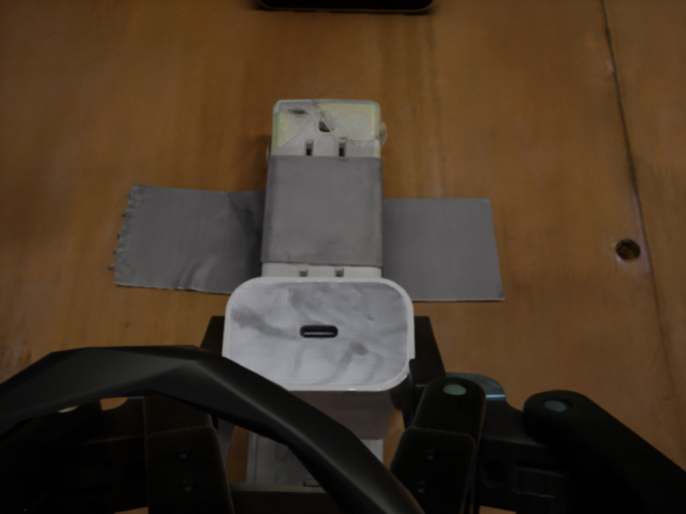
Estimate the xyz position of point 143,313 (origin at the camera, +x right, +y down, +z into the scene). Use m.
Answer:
(-0.076, 0.022, 0.311)

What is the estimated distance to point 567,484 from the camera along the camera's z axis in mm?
153

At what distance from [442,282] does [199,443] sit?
0.20 m

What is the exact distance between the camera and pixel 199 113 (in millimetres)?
360

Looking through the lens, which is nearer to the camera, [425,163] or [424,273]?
[424,273]

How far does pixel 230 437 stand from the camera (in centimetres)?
18.4

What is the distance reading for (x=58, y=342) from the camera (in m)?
0.30

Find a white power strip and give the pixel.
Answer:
[324, 137]

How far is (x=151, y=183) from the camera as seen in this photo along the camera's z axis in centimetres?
34.1

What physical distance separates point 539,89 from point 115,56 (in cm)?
19.4

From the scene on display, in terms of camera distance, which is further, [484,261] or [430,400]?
[484,261]

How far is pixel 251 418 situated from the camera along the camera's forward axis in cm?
6.8

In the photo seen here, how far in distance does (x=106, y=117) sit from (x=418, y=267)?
0.15m

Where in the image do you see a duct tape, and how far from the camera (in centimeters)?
[337,203], 30.0 centimeters

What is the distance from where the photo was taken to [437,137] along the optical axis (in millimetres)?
352

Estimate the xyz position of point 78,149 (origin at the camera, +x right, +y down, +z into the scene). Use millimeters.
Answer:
(-113, -46, 350)

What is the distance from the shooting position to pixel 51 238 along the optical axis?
12.89 inches
